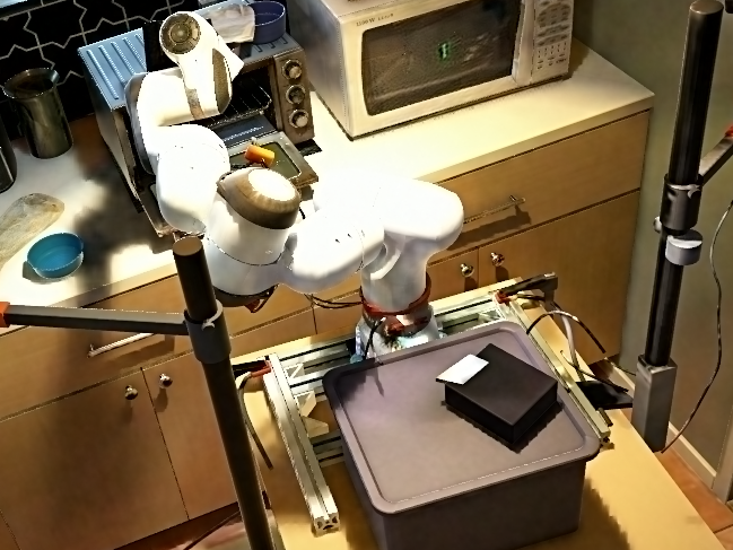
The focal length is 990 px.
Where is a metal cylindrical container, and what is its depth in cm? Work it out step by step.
Location: (41, 105)
Edges: (28, 70), (47, 159)
Apparent span = sqrt((47 - 28)**2 + (159 - 70)**2) = 91 px
True span ~ 21.2 cm
Distance = focal length * true span / apparent span = 990 * 21.2 / 91 = 230.6 cm
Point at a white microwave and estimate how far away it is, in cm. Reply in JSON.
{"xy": [481, 22], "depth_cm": 208.5}
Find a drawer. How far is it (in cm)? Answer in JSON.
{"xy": [513, 203], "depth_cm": 216.7}
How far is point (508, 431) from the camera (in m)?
1.432
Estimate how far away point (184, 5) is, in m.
2.387
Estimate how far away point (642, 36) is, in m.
2.132
